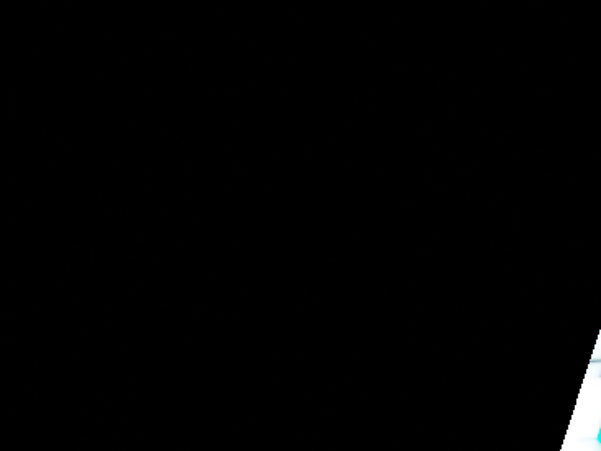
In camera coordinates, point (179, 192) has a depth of 140 cm.
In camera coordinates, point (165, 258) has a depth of 144 cm.
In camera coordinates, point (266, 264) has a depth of 149 cm.
